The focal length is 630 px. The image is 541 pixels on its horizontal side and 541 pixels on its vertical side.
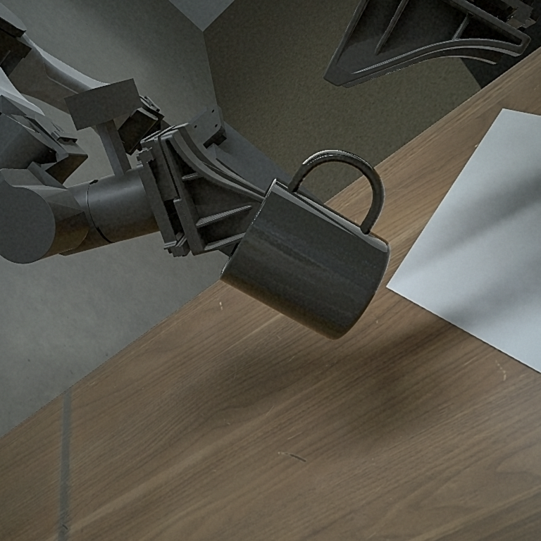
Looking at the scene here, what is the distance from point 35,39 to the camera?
6.266 ft

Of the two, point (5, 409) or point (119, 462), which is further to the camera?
point (5, 409)

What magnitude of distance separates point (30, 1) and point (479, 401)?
2.011m

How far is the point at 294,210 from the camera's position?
0.459 metres

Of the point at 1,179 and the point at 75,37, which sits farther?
the point at 75,37

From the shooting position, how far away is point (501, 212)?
1.930 ft

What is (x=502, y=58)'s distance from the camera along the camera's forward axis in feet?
3.042

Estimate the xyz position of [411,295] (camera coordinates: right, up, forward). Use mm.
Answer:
(137, -24, 615)

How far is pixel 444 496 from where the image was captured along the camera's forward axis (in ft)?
1.683

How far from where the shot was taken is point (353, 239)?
0.466m

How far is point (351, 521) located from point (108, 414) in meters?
0.424

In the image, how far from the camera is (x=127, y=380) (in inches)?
34.24

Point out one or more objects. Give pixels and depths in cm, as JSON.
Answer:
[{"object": "black mug", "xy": [292, 249], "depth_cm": 45.2}]

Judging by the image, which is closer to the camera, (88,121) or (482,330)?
(88,121)

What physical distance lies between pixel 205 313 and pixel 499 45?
0.533m

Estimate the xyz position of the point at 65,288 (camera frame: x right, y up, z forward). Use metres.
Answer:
(-0.462, -0.040, 1.420)

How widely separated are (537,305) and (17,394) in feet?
3.162

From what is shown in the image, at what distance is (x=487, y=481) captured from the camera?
49.6cm
